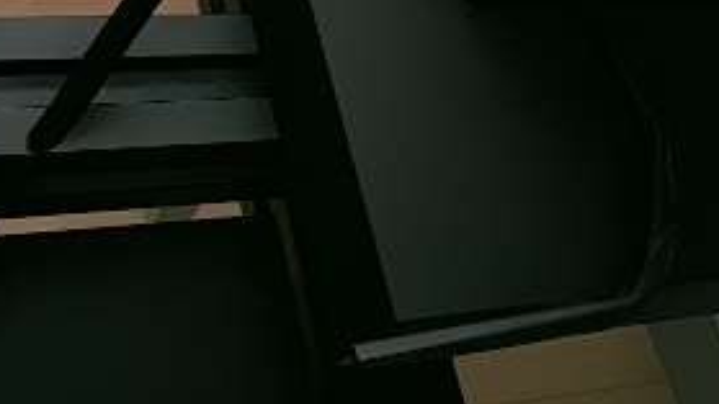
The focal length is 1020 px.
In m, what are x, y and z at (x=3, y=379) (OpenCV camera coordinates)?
(-0.065, 0.033, 0.182)

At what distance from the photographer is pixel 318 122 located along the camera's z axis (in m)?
0.178

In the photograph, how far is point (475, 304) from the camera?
0.164m

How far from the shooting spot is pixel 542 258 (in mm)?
173

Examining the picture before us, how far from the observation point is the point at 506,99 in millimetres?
184

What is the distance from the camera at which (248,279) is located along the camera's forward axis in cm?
20.9

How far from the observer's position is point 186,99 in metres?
0.198

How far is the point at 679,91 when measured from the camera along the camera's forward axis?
0.656 ft

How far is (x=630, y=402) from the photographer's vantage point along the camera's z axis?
115.8 centimetres

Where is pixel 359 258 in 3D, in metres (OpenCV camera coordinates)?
(0.000, 0.009, 0.168)

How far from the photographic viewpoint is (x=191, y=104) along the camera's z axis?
0.631ft
